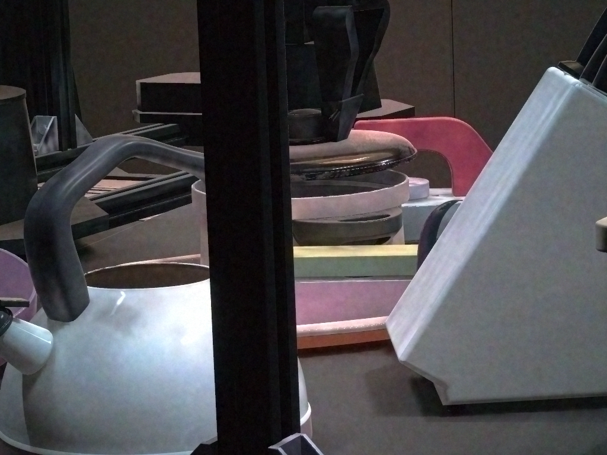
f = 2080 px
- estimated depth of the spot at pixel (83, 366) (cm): 76.4
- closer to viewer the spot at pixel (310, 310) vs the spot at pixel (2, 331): spot at pixel (2, 331)
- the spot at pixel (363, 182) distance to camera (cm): 112.8
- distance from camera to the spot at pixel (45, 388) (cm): 77.0
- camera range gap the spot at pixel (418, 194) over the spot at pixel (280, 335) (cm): 58.4
